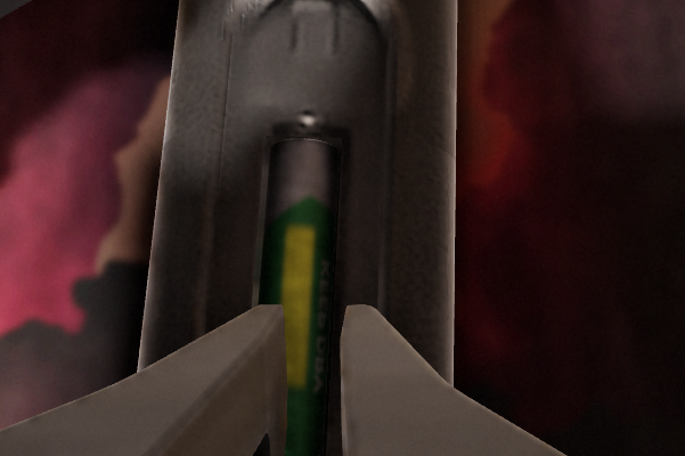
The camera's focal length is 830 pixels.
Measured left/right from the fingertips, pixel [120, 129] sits 3.6 centimetres to the left.
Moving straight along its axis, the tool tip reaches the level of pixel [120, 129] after 5.4 centimetres.
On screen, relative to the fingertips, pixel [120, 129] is higher.
